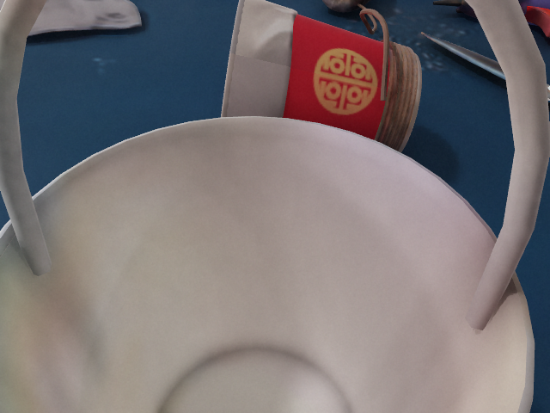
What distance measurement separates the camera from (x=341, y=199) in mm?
92

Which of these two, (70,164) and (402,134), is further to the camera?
(70,164)

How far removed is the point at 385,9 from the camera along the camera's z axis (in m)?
0.364

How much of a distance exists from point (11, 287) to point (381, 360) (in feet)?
0.244

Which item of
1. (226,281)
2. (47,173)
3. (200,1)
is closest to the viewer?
(226,281)

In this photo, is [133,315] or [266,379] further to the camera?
[266,379]

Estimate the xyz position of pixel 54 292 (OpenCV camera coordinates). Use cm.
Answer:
(-3.6, 1.4, 7.4)

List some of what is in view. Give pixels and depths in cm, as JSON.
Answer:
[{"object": "brown cord", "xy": [387, 52], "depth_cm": 17.4}]

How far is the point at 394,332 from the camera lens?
3.69 inches

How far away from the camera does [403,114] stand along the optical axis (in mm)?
186

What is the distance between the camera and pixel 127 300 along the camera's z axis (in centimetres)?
9.5

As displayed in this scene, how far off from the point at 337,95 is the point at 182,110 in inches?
4.04

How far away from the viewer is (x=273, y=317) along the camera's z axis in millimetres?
122

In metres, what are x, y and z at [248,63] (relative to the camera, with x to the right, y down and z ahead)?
(-0.010, -0.054, 0.171)

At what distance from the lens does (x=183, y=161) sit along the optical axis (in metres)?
0.089

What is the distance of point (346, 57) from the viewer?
0.596 ft

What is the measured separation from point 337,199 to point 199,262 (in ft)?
0.119
